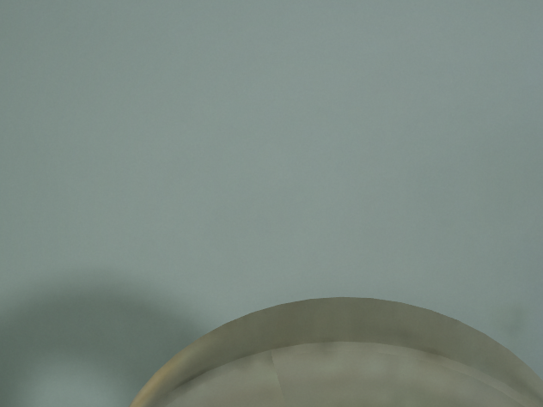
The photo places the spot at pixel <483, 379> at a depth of 0.08 m.
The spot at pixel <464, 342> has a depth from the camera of 0.08 m.
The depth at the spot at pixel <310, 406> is 0.08 m.
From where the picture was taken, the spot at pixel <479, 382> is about 0.08 m away.
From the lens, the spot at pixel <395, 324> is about 0.08 m away.
